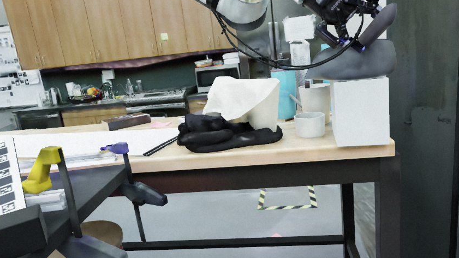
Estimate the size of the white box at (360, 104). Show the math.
Real span ≈ 15.4 cm
Edge pixels: (359, 79), (362, 145)
Apparent span = √((362 - 359)² + (145 - 79)²) = 66 px
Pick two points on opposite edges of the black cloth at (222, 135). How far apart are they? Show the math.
Real span ≈ 26.6 cm
Edge pixels: (179, 132), (279, 140)
Apparent span = √((279 - 179)² + (140 - 132)²) = 100 px
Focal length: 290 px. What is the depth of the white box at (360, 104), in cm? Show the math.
Distance = focal length × real span / apparent span = 290 × 15.4 / 66 = 67.7 cm
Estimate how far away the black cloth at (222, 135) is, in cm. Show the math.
Distance = focal length × real span / apparent span = 290 × 26.6 / 100 = 77.1 cm
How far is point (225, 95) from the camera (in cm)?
83.3
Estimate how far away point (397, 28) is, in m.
1.190
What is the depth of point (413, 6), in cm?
108.5
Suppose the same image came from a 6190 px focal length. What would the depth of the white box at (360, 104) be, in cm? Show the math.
Distance = focal length × real span / apparent span = 6190 × 15.4 / 66 = 1444.3 cm
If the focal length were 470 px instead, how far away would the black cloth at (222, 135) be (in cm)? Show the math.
Distance = focal length × real span / apparent span = 470 × 26.6 / 100 = 125.0 cm
